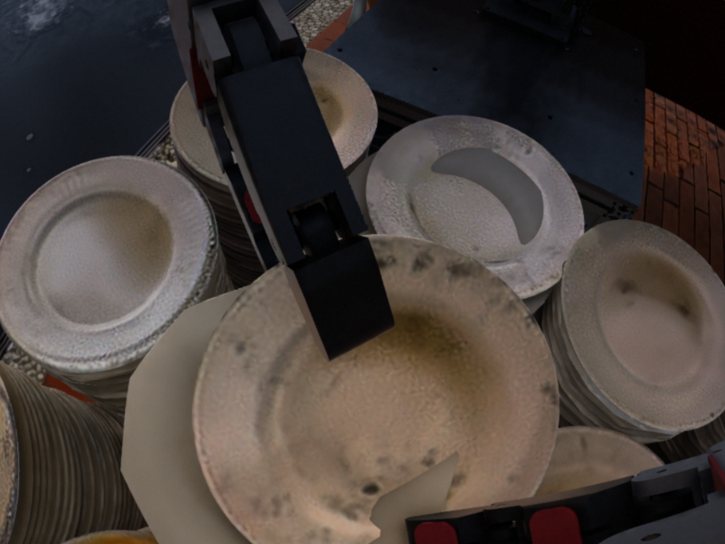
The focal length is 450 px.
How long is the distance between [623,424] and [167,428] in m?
0.372

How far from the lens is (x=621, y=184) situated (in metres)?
0.543

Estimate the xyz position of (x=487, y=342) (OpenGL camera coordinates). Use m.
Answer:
(0.080, -0.046, -0.282)

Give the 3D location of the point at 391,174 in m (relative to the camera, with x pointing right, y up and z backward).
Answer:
(0.029, 0.098, -0.447)

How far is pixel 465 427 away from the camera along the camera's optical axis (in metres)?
0.290

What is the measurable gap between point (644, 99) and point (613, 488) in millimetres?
717

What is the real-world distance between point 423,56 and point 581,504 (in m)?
0.630

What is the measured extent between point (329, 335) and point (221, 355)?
8.1 cm

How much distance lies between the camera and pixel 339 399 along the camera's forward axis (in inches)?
11.05

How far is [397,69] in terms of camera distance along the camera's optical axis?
0.611 m

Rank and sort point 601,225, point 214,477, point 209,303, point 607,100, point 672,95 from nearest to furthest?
point 214,477 → point 209,303 → point 601,225 → point 607,100 → point 672,95

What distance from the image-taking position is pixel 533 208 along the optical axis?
449 millimetres

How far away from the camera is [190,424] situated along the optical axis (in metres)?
0.297

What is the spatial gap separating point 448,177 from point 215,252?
0.829 feet

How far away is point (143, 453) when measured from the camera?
0.274m

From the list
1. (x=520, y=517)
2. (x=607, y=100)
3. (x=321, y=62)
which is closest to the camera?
(x=520, y=517)

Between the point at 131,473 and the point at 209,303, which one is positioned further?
the point at 209,303

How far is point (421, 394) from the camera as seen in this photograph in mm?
288

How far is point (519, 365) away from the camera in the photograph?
0.281 metres

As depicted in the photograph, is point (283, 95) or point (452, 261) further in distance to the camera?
point (452, 261)

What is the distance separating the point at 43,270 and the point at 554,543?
451 mm

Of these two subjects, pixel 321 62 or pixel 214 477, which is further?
pixel 321 62

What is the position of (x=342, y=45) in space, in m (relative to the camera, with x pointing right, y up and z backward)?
(-0.037, 0.344, -0.630)
